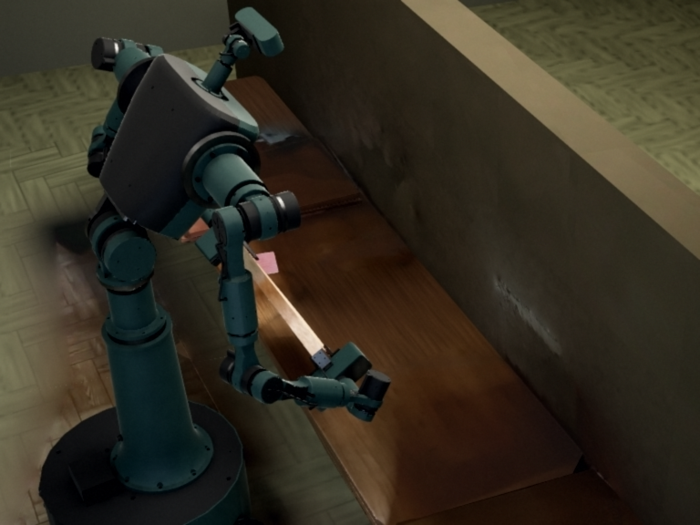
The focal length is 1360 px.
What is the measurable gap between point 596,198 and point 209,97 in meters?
0.803

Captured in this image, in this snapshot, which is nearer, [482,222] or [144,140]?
[144,140]

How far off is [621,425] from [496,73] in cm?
80.4

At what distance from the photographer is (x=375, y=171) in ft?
12.538

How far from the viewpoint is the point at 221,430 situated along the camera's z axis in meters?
3.370

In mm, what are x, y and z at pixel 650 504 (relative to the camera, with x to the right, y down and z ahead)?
(626, 505, 2836)

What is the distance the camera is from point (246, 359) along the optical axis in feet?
8.702

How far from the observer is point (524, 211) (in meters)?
2.994

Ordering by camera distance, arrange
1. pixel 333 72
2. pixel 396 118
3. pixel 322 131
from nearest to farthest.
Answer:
pixel 396 118 < pixel 333 72 < pixel 322 131

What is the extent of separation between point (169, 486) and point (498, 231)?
0.978 metres

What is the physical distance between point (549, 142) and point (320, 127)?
1.483m

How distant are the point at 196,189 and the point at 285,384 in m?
0.425

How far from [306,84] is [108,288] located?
143.5 cm

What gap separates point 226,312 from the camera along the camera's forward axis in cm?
259.9

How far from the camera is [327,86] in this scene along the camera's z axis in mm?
3998

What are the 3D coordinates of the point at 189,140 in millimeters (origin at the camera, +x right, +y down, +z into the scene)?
(-321, -242, 2709)

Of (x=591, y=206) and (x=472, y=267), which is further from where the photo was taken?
(x=472, y=267)

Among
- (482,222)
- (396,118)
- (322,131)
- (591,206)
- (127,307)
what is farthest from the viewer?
(322,131)

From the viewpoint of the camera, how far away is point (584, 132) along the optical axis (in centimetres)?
275.2

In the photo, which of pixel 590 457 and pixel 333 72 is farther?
pixel 333 72

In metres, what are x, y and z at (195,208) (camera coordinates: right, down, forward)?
(-0.318, -0.112, 2.800)

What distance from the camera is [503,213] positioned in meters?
3.100

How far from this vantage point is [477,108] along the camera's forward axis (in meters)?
3.068
